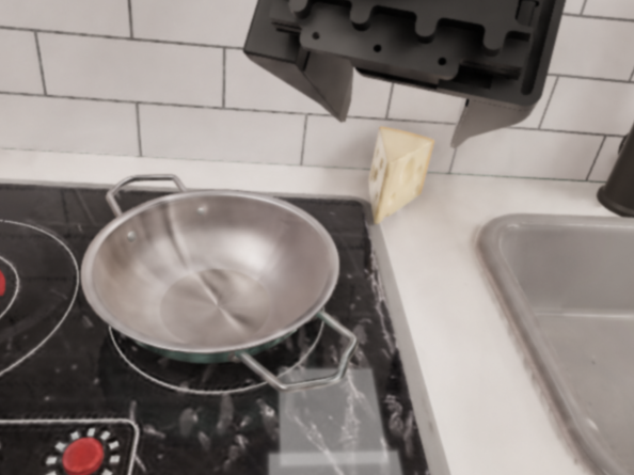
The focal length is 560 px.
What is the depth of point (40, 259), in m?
0.252
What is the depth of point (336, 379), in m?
0.184
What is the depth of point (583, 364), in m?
0.332
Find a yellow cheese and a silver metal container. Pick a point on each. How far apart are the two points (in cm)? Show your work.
Yellow cheese: pixel (391, 153), depth ≈ 29.8 cm
Silver metal container: pixel (201, 298), depth ≈ 24.4 cm
Offset across the image ≈ 11.1 cm
Depth offset = 29.8 − 24.4 = 5.4 cm
Distance = √(offset across the image² + depth offset²) = √(11.1² + 5.4²) = 12.3 cm
